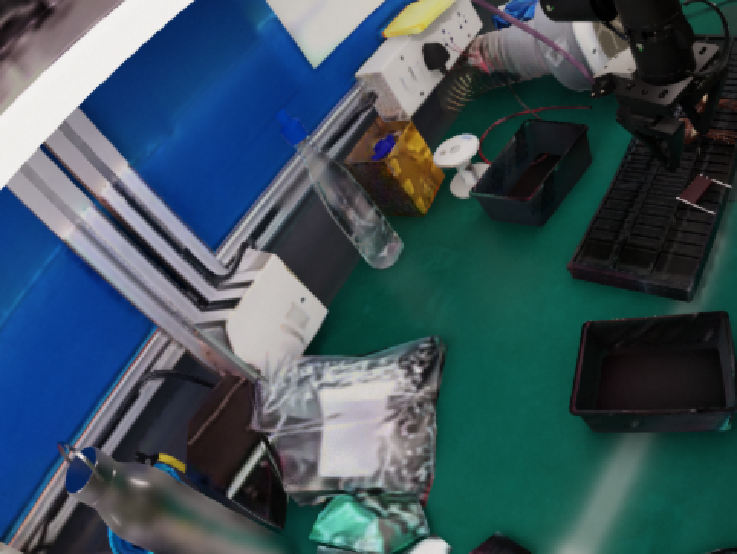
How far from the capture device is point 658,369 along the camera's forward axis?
17.95 inches

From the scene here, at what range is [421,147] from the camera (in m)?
0.774

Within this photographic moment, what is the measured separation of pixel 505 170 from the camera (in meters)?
0.704

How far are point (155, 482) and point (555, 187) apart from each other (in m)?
0.533

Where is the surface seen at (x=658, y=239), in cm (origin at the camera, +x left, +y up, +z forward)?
(-30.1, 3.7, 52.9)

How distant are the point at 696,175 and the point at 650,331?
223mm

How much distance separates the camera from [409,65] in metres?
0.735

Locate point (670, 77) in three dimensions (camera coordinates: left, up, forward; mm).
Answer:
(-262, 170, 414)

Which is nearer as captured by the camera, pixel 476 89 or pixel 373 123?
pixel 373 123

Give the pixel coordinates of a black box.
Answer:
[662,387]

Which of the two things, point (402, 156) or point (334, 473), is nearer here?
point (334, 473)

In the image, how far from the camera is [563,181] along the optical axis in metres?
0.645

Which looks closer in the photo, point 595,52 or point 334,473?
point 334,473

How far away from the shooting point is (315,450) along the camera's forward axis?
558 mm

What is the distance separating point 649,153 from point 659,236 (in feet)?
0.445

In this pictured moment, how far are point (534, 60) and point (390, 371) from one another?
20.12 inches

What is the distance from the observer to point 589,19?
43.4cm

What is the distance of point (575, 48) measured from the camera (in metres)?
0.661
